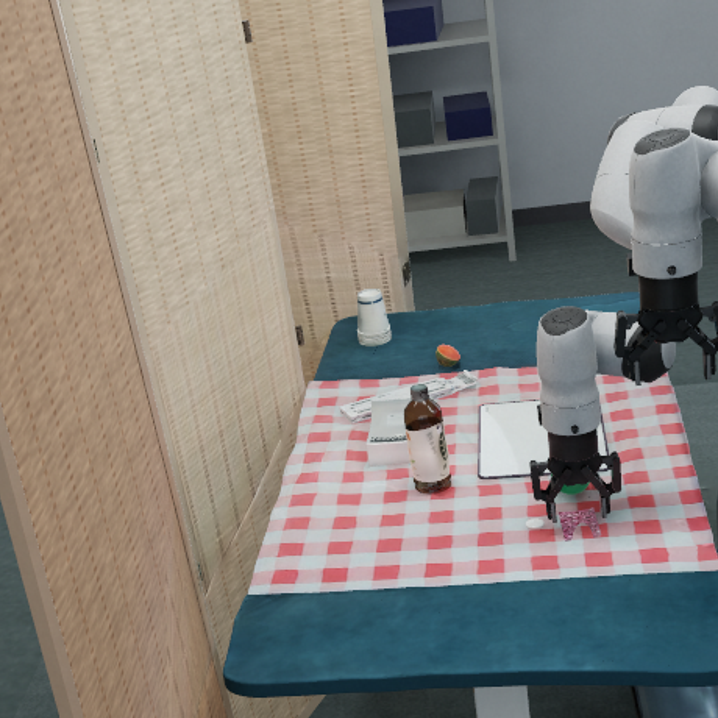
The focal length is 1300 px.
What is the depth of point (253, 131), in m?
2.482
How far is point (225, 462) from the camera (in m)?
2.485
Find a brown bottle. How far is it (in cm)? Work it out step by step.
Pixel: (423, 469)
Edge pixels: (407, 449), (446, 443)
Span in the image = sqrt((446 - 407)^2 + (449 - 443)^2) = 39 px
True span ≈ 6.6 cm
Depth = focal length * true span / span in the image = 1300 * 6.6 / 39 = 220.0 cm
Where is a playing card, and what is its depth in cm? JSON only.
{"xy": [567, 520], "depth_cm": 207.2}
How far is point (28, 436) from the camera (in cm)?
130.2
